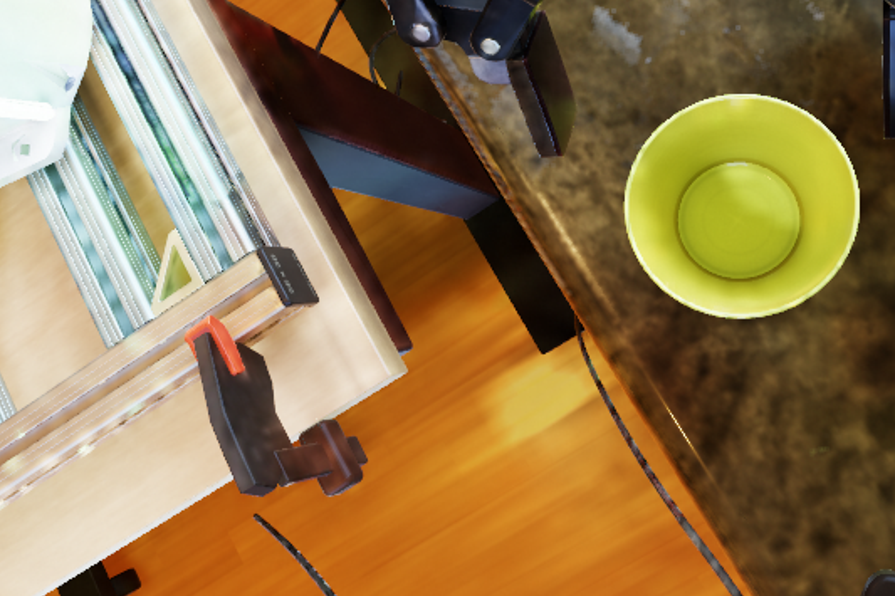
The real width of the yellow green cup is roughly 7.7 cm.
The yellow green cup sits 38.1 cm from the camera.
